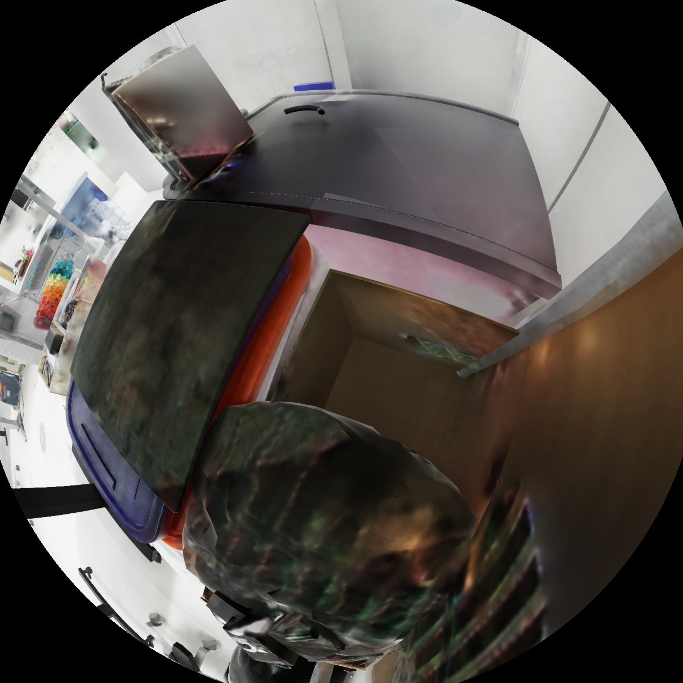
- the dark lid near (166, 294) z-depth: 217 mm
- the spot at (300, 471) distance from lens: 163 mm
- nearer item, the spot at (155, 329) vs the spot at (573, 488): the spot at (573, 488)
